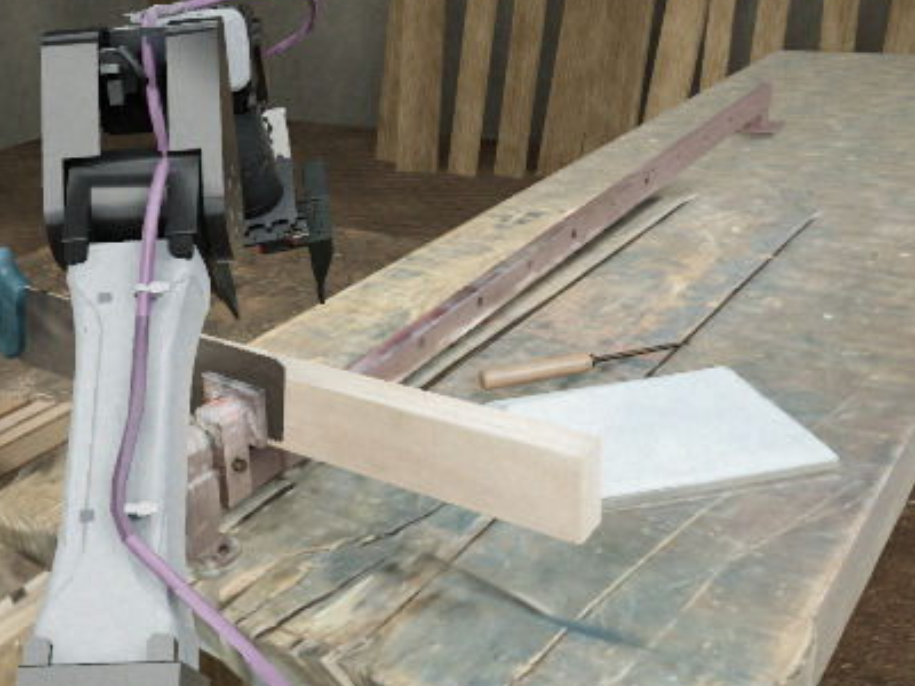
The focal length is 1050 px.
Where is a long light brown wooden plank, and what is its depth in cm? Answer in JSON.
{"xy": [552, 463], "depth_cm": 62.3}
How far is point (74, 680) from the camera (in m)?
0.410
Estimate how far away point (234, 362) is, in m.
0.769
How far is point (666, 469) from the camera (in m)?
0.803
